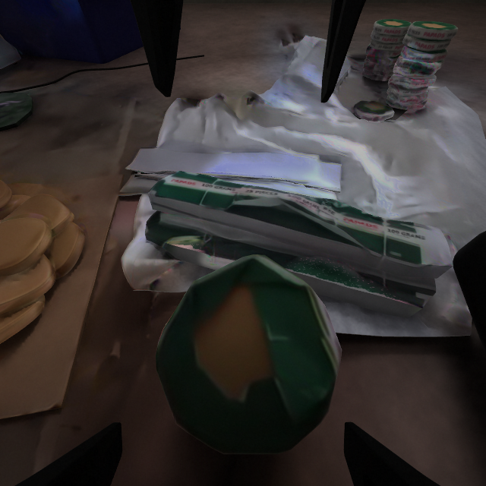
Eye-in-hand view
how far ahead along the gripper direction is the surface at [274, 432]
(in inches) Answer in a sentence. For the fingertips to be even with the surface at [274, 432], the arm must advance 0.2 in.
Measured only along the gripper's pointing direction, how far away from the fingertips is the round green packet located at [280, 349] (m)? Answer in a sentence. The forward offset of the round green packet located at [280, 349] from the gripper's fingertips along the gripper's pointing direction is 0.029 m.
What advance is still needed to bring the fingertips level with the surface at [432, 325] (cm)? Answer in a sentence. Depth-wise, along the approach, the surface at [432, 325] lies in front of the fingers by 16.1 cm.
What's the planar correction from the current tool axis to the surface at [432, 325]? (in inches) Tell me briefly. The gripper should go 8.5 in right and 1.1 in down.
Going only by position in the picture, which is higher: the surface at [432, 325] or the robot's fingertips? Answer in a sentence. In the picture, the surface at [432, 325] appears higher than the robot's fingertips.
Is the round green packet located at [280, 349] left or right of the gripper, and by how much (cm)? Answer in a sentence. The lateral offset of the round green packet located at [280, 349] from the gripper fingertips is 2.4 cm right.
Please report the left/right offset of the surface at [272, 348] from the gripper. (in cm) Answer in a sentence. To be in line with the surface at [272, 348], the fingertips should slide 2.0 cm right.
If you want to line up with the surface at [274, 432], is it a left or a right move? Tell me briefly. Measured against the claw, the surface at [274, 432] lies right.
